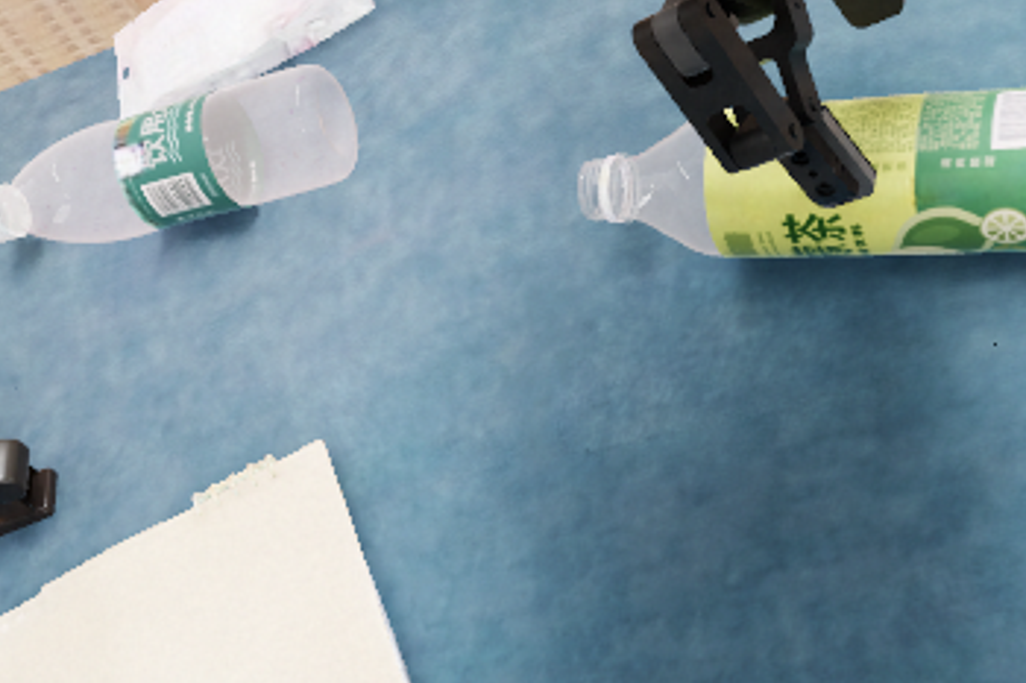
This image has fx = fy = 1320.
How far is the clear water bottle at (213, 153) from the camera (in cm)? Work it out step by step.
Actual span: about 20.9 cm
Opposite edges: (0, 215), (352, 114)
Span in the image = sqrt((352 - 0)^2 + (215 - 114)^2) = 366 px
Distance = focal length * actual span / span in the image = 1320 * 20.9 / 366 = 75.4 cm
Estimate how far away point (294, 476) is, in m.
0.586
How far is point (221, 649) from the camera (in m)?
0.548
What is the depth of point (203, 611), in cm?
56.3
